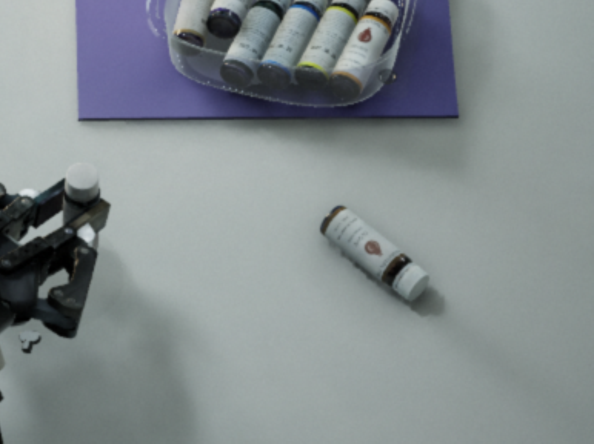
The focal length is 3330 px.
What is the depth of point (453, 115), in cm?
225.3
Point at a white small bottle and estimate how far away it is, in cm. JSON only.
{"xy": [257, 33], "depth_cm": 226.1}
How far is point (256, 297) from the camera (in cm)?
217.0
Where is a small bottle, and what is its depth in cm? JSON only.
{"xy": [343, 231], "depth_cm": 217.4}
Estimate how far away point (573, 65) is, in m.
2.283
